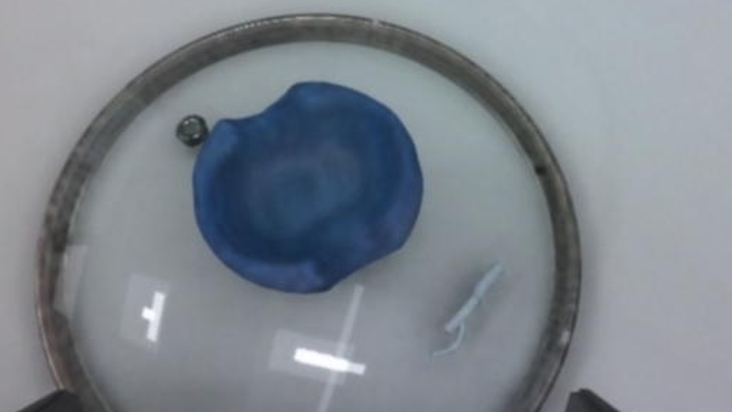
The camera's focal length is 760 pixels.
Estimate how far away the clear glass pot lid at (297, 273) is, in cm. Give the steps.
Actual span: about 16.9 cm
Opposite edges: (34, 273), (581, 273)
Apparent span = 581 - 34 = 547 px
Distance from the camera = focal length * actual span / apparent span = 760 * 16.9 / 547 = 23.5 cm
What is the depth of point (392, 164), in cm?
20.6
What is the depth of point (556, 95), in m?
0.278
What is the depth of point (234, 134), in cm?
20.6
